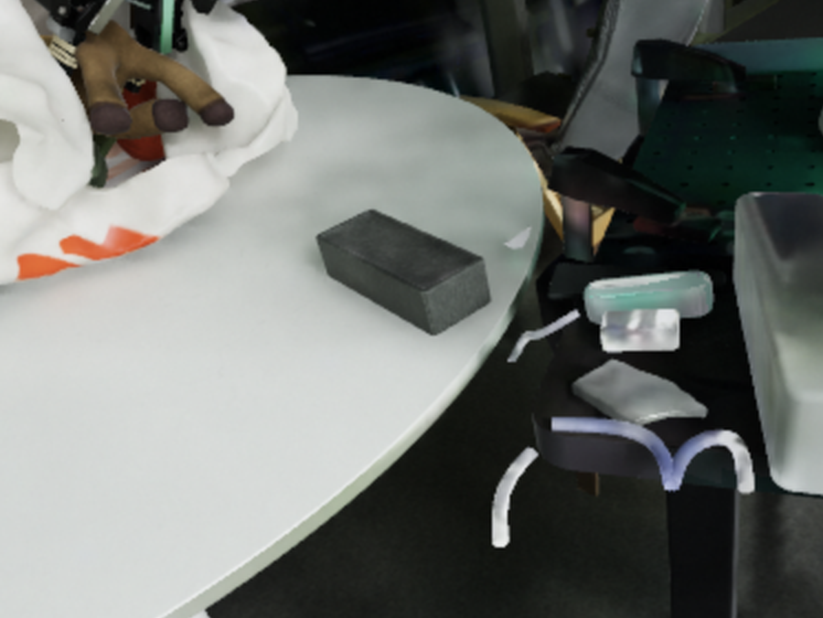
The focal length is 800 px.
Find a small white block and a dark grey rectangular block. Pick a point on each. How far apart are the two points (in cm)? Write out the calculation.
Small white block: at (623, 327), depth ≈ 39.5 cm
Dark grey rectangular block: at (380, 268), depth ≈ 49.2 cm
Offset in the image plane ≈ 14.0 cm
Depth offset = 49.2 - 39.5 = 9.7 cm
Distance = sqrt(offset in the image plane^2 + depth offset^2) = sqrt(14.0^2 + 9.7^2) = 17.0 cm
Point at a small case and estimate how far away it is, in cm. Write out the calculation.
Pixel: (671, 294)
Edge pixels: (584, 301), (712, 292)
Size in pixels = sqrt((712 - 584)^2 + (301 - 292)^2) = 128 px
Physical size ≈ 6.5 cm
Depth = focal length * physical size / size in pixels = 800 * 6.5 / 128 = 40.6 cm
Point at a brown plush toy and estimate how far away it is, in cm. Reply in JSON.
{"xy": [107, 80], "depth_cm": 57.3}
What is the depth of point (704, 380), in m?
0.377
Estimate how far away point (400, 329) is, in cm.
49.2
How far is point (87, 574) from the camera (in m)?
0.365
